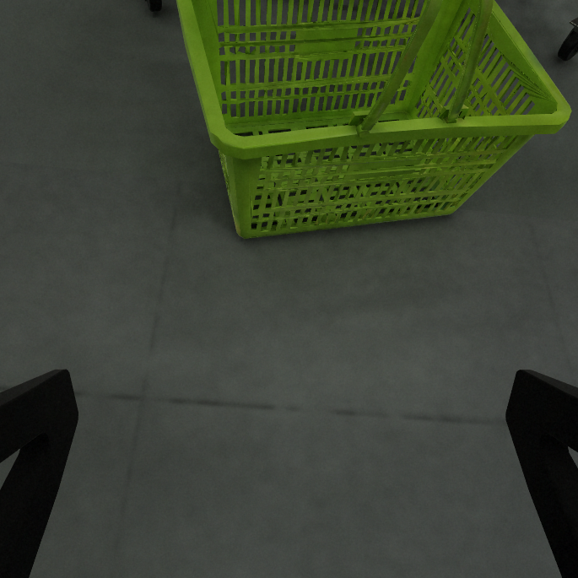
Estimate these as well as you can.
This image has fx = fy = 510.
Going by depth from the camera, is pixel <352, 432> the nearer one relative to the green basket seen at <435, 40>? Yes.
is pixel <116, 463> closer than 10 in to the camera No.
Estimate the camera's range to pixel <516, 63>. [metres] Approx. 0.540 m.
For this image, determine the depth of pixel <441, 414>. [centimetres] Approx. 51.6 cm.
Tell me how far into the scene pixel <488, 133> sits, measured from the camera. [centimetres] Approx. 47.5 cm.
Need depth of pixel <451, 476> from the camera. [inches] Approx. 19.1 in.
